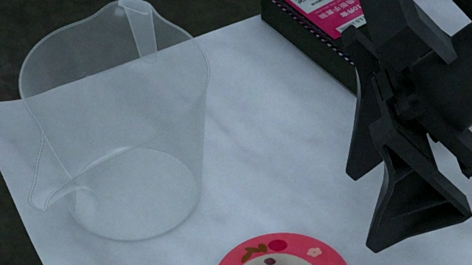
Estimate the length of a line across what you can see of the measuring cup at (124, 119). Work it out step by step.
True size ≈ 13.8 cm
Endpoints: (27, 112), (204, 126)
Size in the image = √((204 - 27)² + (126 - 112)²) = 178 px
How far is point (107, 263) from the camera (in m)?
1.143
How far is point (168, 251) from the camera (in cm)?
115.0
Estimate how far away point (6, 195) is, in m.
2.177
